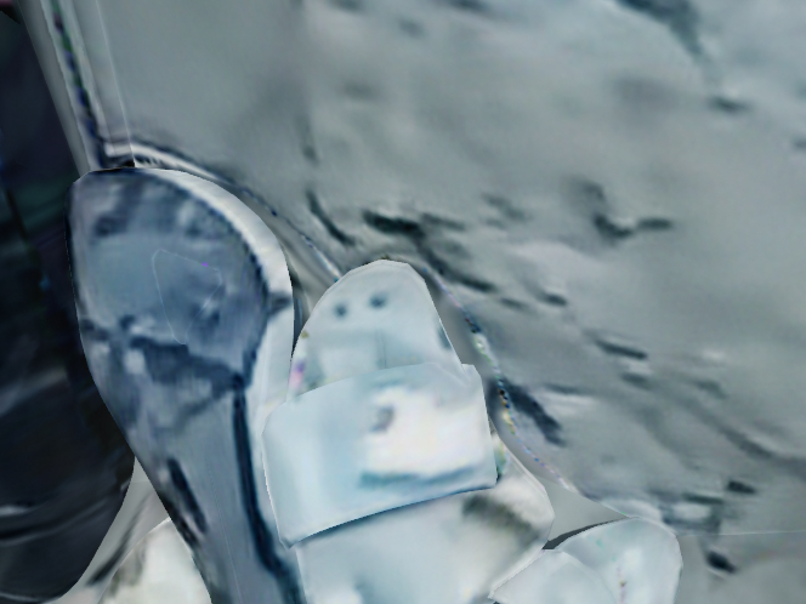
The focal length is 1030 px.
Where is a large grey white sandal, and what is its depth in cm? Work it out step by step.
Pixel: (376, 432)
Edges: (278, 532), (486, 412)
Size in pixels = √((486 − 278)² + (532 − 412)²) = 240 px
Actual size ≈ 10.1 cm
Depth = focal length × actual size ÷ size in pixels = 1030 × 10.1 ÷ 240 = 43.3 cm
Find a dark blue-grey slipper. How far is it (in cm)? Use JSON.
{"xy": [176, 385], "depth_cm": 43.9}
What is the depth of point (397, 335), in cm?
41.9
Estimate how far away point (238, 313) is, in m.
0.416
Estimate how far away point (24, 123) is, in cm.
38.6
